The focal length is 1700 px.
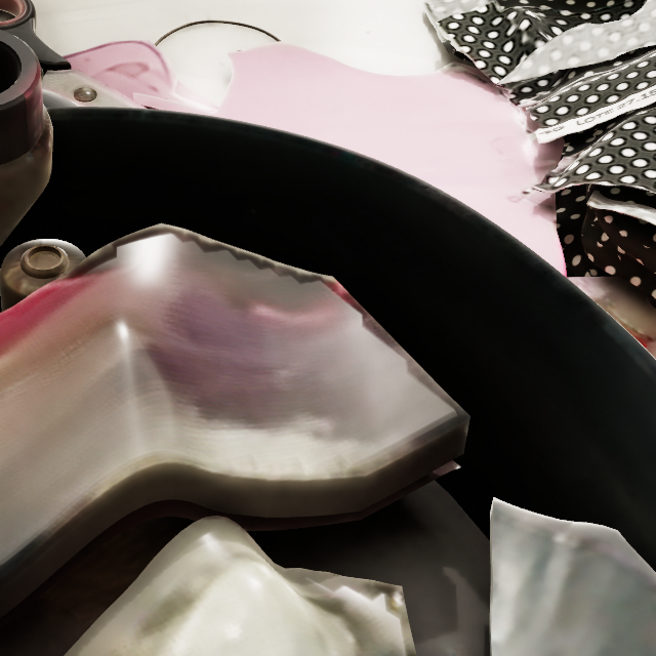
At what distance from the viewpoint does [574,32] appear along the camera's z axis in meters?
0.625

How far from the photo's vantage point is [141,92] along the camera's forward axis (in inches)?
24.51

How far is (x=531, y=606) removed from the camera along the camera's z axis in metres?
0.371

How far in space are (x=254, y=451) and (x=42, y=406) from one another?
0.048 metres

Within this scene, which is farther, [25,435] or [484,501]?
[484,501]

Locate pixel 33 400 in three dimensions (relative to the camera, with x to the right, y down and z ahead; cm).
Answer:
(-6.6, 1.6, 37.7)

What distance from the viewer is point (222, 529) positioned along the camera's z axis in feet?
1.235

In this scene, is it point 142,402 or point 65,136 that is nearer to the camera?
point 142,402

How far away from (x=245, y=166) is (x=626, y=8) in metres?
0.266

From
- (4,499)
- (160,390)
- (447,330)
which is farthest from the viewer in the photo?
(447,330)

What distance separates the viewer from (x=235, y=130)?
0.448 meters

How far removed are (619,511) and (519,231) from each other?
14.4 cm

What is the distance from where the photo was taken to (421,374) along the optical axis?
16.25 inches

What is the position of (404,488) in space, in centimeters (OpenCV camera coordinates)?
(1.9, 3.9, 41.4)

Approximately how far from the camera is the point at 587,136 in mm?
571

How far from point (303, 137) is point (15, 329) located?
9.7 centimetres

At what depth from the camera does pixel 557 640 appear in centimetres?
36.2

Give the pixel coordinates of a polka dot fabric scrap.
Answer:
(564,49)
